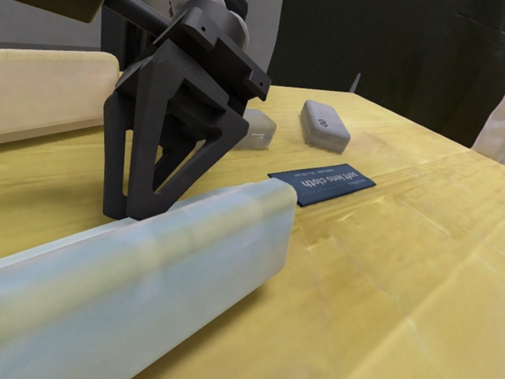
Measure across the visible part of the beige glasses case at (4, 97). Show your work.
True size ≈ 8.4 cm
Edge pixels: (3, 142), (6, 48)
Size in pixels = √((6 − 3)² + (142 − 48)²) = 94 px
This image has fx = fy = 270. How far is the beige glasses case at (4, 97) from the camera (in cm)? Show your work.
Distance = focal length × true size ÷ size in pixels = 270 × 8.4 ÷ 94 = 24.1 cm
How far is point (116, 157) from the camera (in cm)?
16.8
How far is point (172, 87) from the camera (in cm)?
13.5
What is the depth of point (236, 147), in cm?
36.1
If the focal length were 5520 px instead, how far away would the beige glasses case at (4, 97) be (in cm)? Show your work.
Distance = focal length × true size ÷ size in pixels = 5520 × 8.4 ÷ 94 = 493.3 cm
